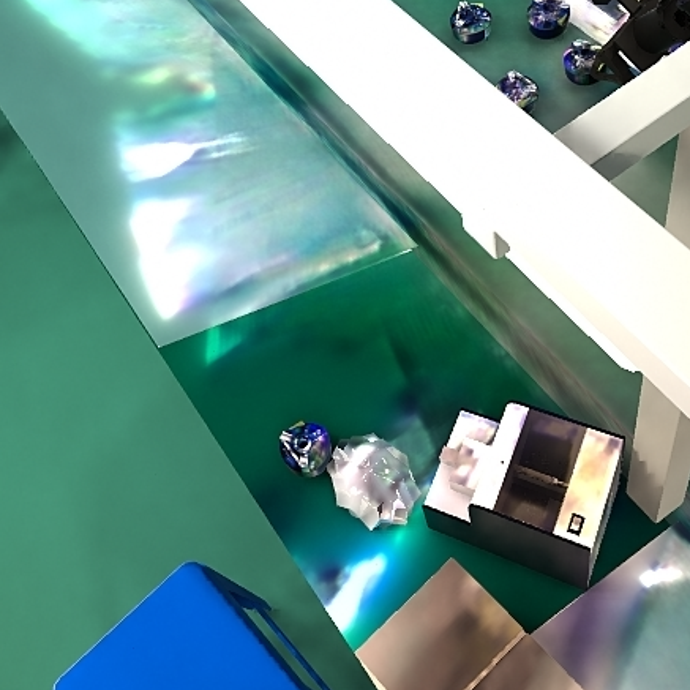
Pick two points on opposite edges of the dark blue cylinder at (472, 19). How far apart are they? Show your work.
Actual span ≈ 7.2 cm
Endpoints: (461, 42), (481, 3)
Span in the image = √((481 - 461)² + (42 - 3)²) = 44 px
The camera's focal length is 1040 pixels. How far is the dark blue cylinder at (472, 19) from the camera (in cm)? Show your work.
Distance from the camera = focal length × actual span / span in the image = 1040 × 7.2 / 44 = 170.2 cm
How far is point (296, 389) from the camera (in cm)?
139.7
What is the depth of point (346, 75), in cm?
61.4
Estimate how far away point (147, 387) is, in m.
2.297
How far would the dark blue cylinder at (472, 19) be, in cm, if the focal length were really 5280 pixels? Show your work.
Distance from the camera = focal length × actual span / span in the image = 5280 × 7.2 / 44 = 864.0 cm
